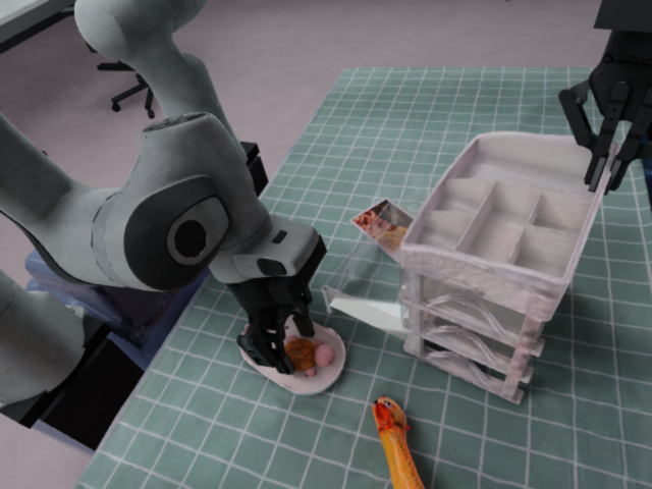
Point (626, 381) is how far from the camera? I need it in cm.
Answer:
51.0 cm.
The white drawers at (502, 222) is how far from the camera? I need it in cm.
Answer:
46.3 cm.
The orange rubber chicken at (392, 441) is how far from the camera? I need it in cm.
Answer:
46.0 cm.
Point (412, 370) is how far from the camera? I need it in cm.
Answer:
56.3 cm.
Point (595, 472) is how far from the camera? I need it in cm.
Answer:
45.2 cm.
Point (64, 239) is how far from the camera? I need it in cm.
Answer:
38.0 cm.
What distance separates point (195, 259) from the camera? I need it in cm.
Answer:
Somewhere near 36.5 cm.
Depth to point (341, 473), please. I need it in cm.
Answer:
Approximately 49.3 cm.
